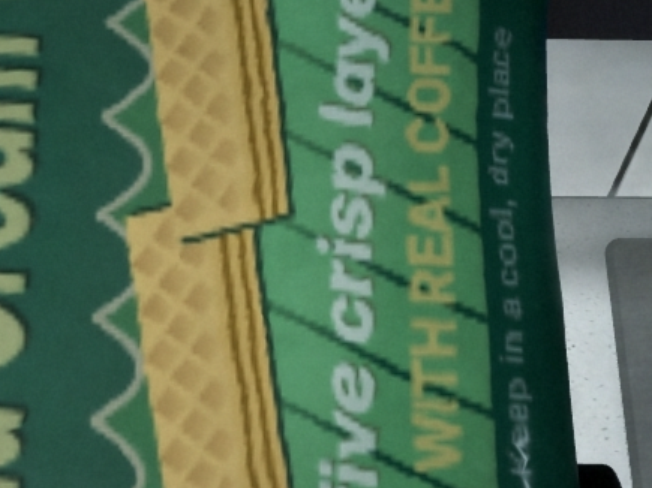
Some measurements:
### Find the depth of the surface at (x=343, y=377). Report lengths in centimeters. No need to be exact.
7 cm

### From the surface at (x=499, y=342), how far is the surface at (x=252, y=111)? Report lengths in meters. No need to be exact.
0.02 m

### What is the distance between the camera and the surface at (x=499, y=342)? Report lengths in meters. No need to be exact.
0.07 m

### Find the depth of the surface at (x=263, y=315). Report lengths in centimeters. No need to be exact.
7 cm

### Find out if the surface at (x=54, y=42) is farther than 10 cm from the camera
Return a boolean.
false

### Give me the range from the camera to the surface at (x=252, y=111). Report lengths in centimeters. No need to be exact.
7 cm

